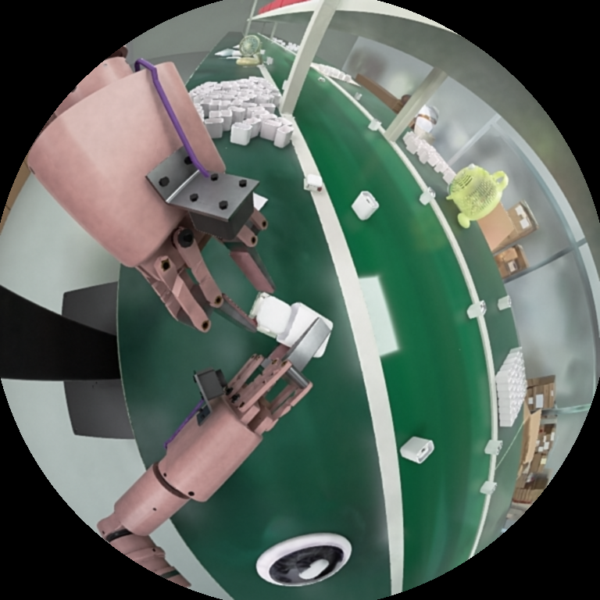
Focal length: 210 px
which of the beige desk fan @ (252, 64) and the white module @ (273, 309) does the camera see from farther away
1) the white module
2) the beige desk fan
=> 2
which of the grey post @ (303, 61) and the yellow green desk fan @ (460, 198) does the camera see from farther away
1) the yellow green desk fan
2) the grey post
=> 1
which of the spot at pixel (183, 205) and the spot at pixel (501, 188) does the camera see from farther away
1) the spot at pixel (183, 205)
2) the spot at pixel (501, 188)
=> 2
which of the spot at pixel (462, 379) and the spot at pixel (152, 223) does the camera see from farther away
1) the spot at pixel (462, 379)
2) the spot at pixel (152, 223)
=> 1
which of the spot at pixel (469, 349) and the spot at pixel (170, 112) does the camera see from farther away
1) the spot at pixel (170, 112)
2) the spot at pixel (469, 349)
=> 2
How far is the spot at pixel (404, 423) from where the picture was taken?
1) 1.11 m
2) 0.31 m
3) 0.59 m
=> 2
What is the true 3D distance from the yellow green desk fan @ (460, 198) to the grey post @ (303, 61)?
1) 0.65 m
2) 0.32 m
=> 1
